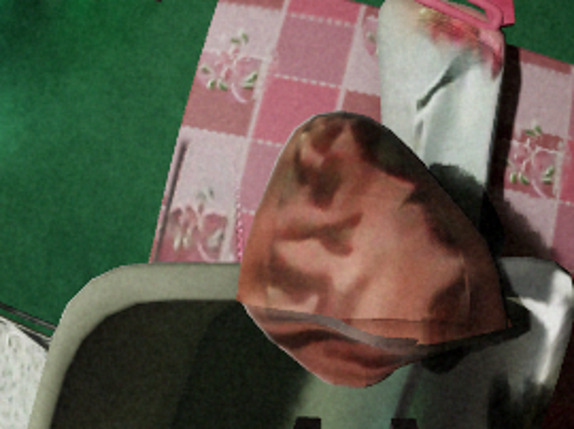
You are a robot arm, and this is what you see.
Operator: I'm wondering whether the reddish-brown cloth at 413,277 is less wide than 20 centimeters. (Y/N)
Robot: Y
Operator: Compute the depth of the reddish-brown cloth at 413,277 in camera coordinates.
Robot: 23.4 centimeters
